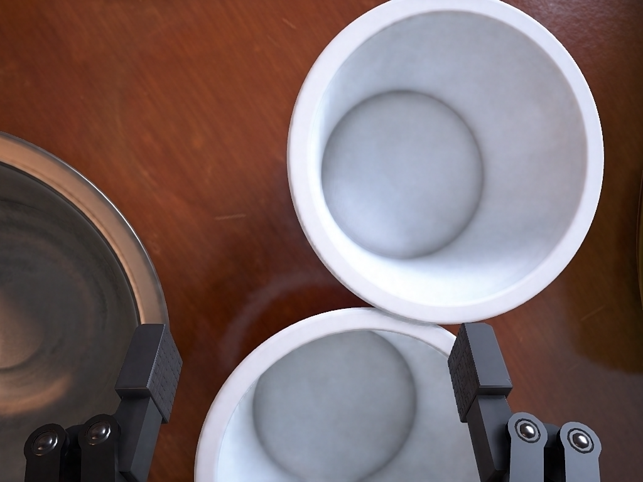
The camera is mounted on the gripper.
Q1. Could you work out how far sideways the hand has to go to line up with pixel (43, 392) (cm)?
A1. left: 11.6 centimeters

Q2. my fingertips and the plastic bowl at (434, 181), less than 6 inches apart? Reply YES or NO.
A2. YES

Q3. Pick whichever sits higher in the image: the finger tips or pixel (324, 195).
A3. pixel (324, 195)

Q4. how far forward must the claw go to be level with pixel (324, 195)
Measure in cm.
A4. 9.5 centimeters

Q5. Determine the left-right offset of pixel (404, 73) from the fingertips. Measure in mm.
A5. right: 36 millimeters

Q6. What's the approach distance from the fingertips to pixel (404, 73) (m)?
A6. 0.122 meters

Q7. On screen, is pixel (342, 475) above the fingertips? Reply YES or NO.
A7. NO

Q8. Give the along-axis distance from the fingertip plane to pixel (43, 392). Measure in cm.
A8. 2.9 centimeters

